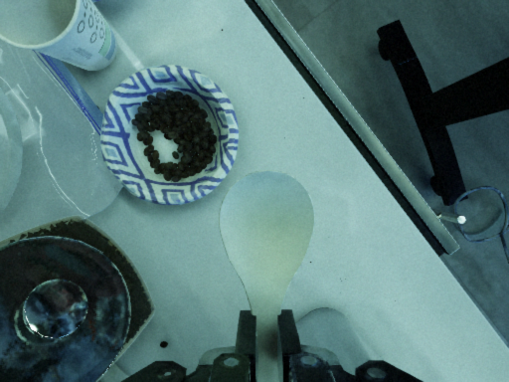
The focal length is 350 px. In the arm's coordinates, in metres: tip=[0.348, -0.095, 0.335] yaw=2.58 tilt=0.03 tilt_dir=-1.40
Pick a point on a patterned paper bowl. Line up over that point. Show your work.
Patterned paper bowl: pixel (128, 169)
Where the gripper would land: (263, 229)
Offset right in the image ≈ -0.153 m
Offset up in the image ≈ 0.072 m
Image right, in the arm's axes = (cos(yaw), sin(yaw)) = (cos(2.58), sin(2.58)) = (-0.846, 0.533)
Image up, in the arm's axes = (-sin(yaw), cos(yaw)) = (-0.533, -0.846)
Move = offset right · image right + offset up · image up = -0.153 · (-0.846, 0.533) + 0.072 · (-0.533, -0.846) = (0.091, -0.142) m
Goal = tip + move = (0.348, -0.095) + (0.091, -0.142) = (0.439, -0.237) m
Length of the move = √(0.091² + (-0.142)²) = 0.169 m
Lined up before moving (within 0.02 m)? 0.169 ≥ 0.02, so no
